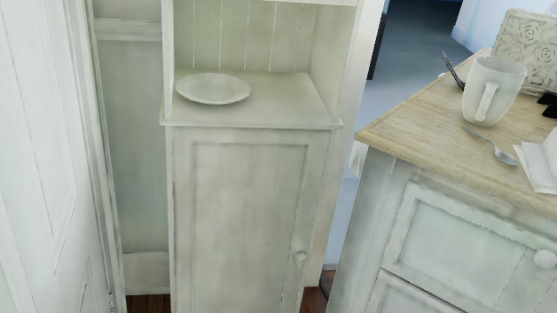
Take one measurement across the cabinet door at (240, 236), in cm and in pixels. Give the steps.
Real size ≈ 34.1 cm
Opposite edges: (174, 236), (309, 236)
Apparent size = 309 - 174 = 135 px
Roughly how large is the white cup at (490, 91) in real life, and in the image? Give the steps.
Real size ≈ 13.4 cm
Opposite edges: (478, 124), (503, 58)
Apparent size = sqrt((503 - 478)^2 + (124 - 58)^2) = 71 px
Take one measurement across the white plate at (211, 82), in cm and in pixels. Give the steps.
Real size ≈ 17.2 cm
Opposite edges: (175, 88), (251, 88)
Apparent size = 251 - 175 = 76 px
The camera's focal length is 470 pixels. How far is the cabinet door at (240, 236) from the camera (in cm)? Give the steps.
Depth = focal length * real size / apparent size = 470 * 34.1 / 135 = 118.7 cm
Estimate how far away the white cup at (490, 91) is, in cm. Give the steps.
Depth = focal length * real size / apparent size = 470 * 13.4 / 71 = 88.7 cm
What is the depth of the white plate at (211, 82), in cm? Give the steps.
Depth = focal length * real size / apparent size = 470 * 17.2 / 76 = 106.4 cm
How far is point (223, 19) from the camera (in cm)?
114.2
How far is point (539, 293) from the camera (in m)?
0.782
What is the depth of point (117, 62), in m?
1.207
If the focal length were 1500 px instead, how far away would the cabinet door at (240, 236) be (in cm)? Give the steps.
Depth = focal length * real size / apparent size = 1500 * 34.1 / 135 = 378.9 cm
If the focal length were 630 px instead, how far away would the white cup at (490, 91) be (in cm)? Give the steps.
Depth = focal length * real size / apparent size = 630 * 13.4 / 71 = 118.9 cm
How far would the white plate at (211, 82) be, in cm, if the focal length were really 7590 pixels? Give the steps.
Depth = focal length * real size / apparent size = 7590 * 17.2 / 76 = 1717.7 cm
